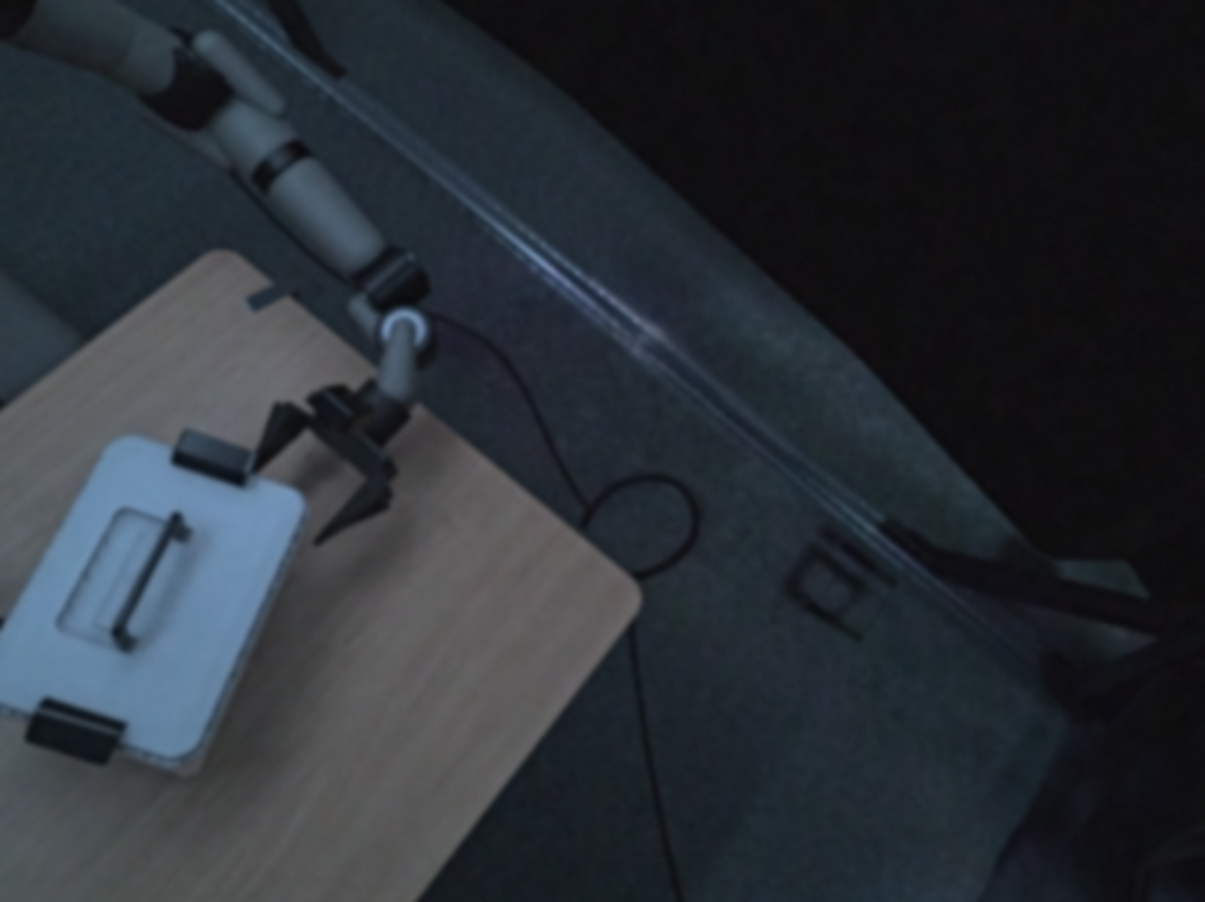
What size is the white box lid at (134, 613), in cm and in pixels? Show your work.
Real size ~ 26.6 cm
Edges: (70, 756), (215, 438)
Size in pixels = sqrt((215 - 70)**2 + (756 - 438)**2) = 349 px
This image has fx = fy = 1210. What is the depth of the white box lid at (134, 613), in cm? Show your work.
Distance = focal length * real size / size in pixels = 1210 * 26.6 / 349 = 92.2 cm
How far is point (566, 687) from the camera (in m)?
1.174
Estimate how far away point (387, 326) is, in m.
1.166
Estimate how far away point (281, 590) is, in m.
1.154
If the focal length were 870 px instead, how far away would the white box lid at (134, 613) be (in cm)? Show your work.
Distance = focal length * real size / size in pixels = 870 * 26.6 / 349 = 66.3 cm
